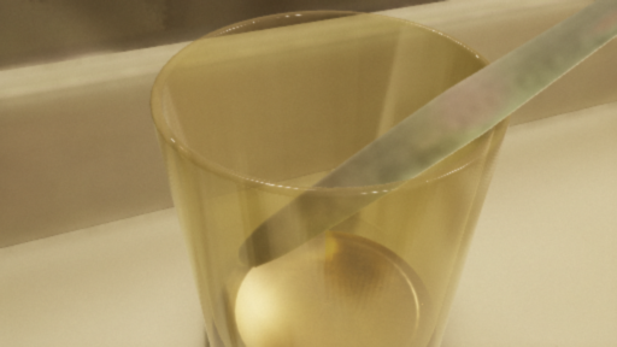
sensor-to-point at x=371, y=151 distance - 11.2 cm
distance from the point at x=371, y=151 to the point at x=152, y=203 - 12.3 cm
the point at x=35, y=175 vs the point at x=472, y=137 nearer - The point at x=472, y=137
